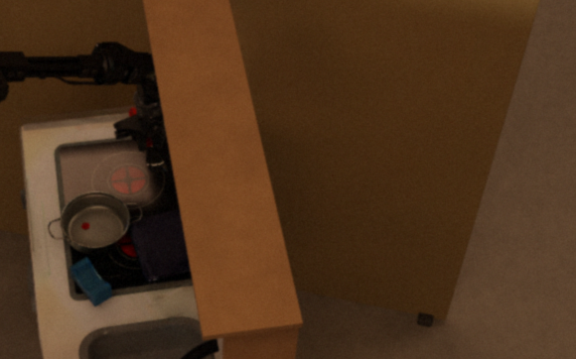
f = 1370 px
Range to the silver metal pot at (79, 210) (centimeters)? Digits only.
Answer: 200
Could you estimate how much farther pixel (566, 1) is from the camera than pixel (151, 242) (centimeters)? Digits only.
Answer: 132
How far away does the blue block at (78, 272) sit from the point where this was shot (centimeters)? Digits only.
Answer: 191
